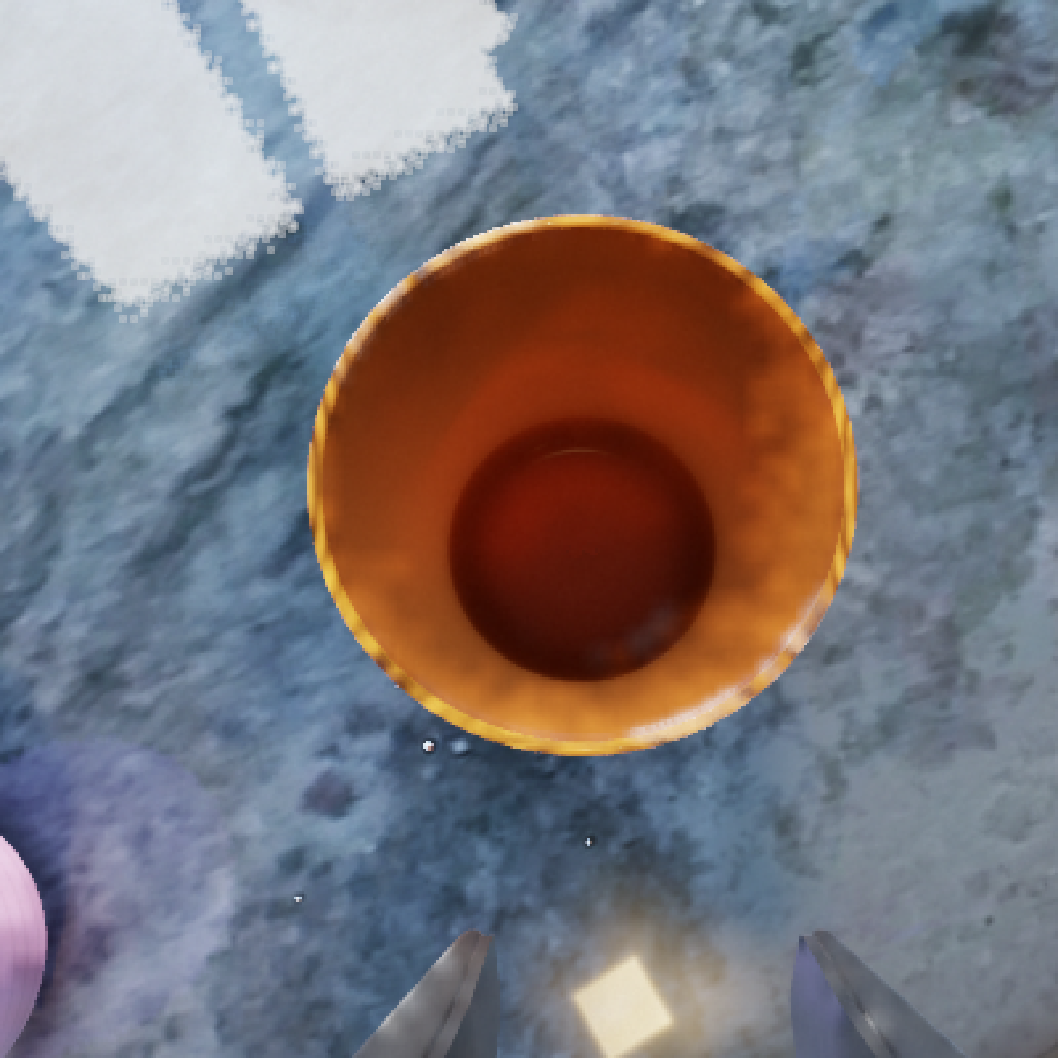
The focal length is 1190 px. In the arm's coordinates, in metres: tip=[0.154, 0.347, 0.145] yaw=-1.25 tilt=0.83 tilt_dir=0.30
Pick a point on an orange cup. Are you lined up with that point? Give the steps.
Orange cup: at (562, 575)
Going straight down, the gripper lands at: (609, 823)
Gap right in the picture ~ -0.010 m
Gap up in the picture ~ 0.050 m
Picture right, in the arm's axes = (cos(yaw), sin(yaw)) = (cos(-1.25), sin(-1.25)) = (0.315, -0.949)
Picture up, in the arm's axes = (-sin(yaw), cos(yaw)) = (0.949, 0.315)
Move = gap right * picture right + gap up * picture up = -0.010 * (0.315, -0.949) + 0.050 * (0.949, 0.315) = (0.044, 0.025) m
Target = tip + move = (0.154, 0.347) + (0.044, 0.025) = (0.198, 0.372) m
Distance to move = sqrt(0.044**2 + 0.025**2) = 0.051 m
Lined up (within 0.02 m)? 0.051 >= 0.02, so no
